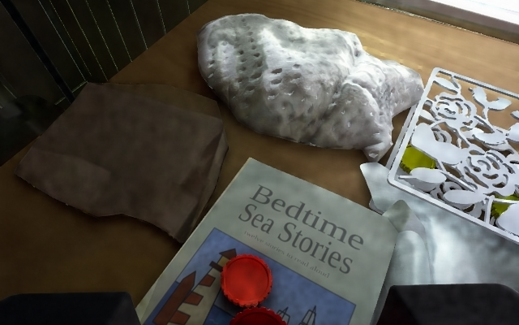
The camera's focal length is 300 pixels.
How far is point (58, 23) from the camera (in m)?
1.03
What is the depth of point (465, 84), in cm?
34.8
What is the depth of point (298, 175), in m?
0.28
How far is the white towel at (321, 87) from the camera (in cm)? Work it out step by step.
True size ≈ 22.8 cm
Opposite edges: (198, 55), (406, 109)
Size in the image = √((406 - 198)² + (109 - 55)²) = 215 px
Distance from the camera = focal length × true size / size in the image = 300 × 22.8 / 215 = 31.8 cm
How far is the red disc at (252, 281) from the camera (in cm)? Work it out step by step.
True size ≈ 3.3 cm
Opposite edges: (220, 281), (271, 281)
Size in the image = 271 - 220 = 51 px
Distance from the camera = focal length × true size / size in the image = 300 × 3.3 / 51 = 19.4 cm
